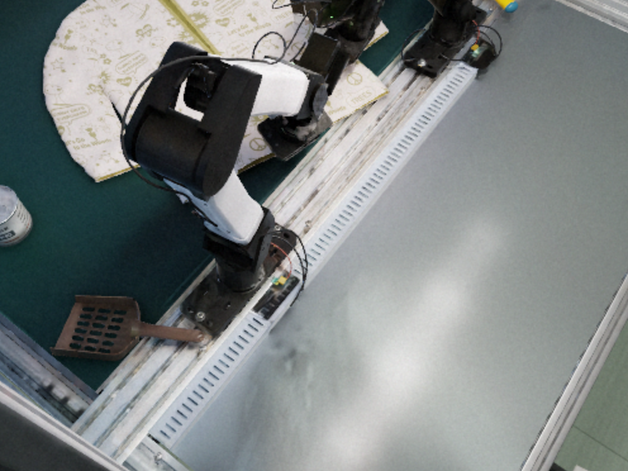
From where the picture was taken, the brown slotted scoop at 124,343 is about 36.0 inches away.
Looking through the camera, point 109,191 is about 41.1 inches away.
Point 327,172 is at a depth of 42.1 inches.
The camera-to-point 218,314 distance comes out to 36.3 inches.
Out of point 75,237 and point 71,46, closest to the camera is point 75,237.
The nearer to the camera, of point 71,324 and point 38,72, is point 71,324.
